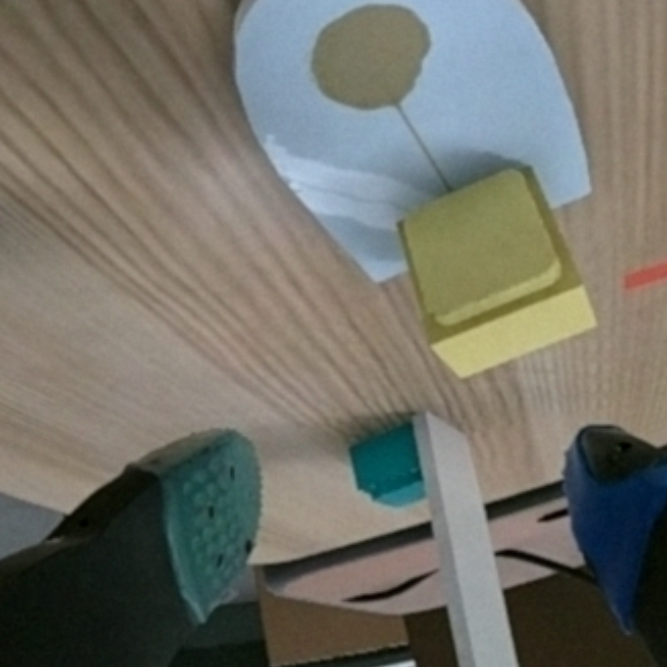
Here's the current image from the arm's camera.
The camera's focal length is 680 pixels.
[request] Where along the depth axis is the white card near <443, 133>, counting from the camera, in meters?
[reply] It's about 0.125 m away.
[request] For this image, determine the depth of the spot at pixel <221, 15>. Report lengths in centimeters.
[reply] The depth is 10.2 cm.
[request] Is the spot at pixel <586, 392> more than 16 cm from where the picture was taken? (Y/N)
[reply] Y.
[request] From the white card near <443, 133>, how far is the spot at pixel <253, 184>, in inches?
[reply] 1.6 in or so.
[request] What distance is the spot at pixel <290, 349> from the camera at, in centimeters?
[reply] Somewhere near 19.9 cm.
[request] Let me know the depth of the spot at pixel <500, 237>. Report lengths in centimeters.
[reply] 12.6 cm.
